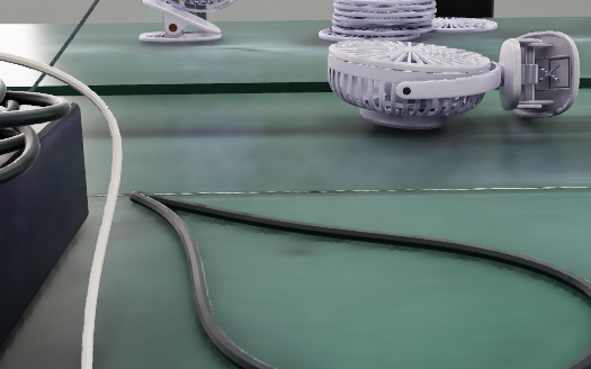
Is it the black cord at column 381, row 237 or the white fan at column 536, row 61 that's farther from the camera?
The white fan
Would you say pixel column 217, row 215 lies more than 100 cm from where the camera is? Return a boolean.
False
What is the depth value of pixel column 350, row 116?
About 88.0 cm
